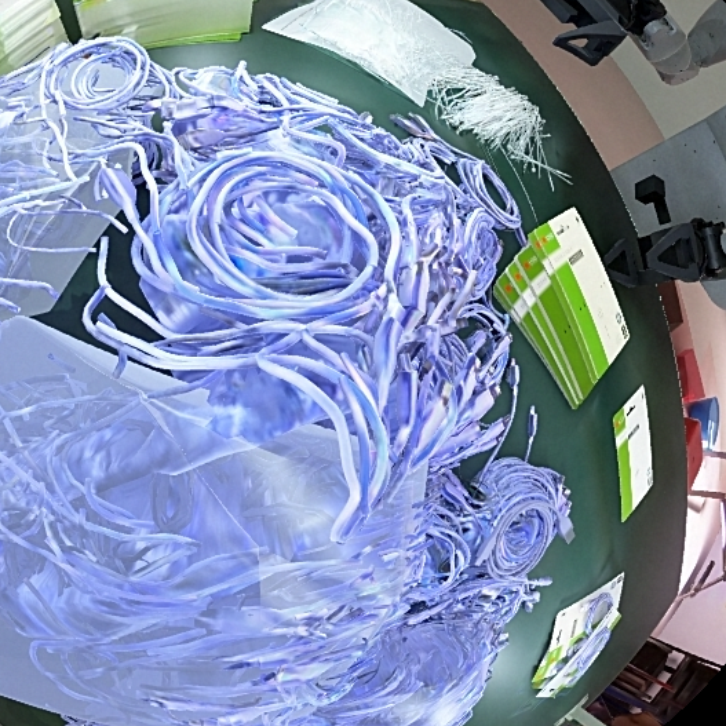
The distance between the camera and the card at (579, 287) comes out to 34.1 centimetres.
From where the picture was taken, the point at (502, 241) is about 32.5 centimetres away.
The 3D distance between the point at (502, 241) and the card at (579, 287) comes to 11.1 centimetres.
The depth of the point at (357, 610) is 13.1 centimetres.
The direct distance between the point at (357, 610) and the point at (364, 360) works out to 11.1 centimetres.
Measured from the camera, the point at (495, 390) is 20.9 centimetres away.
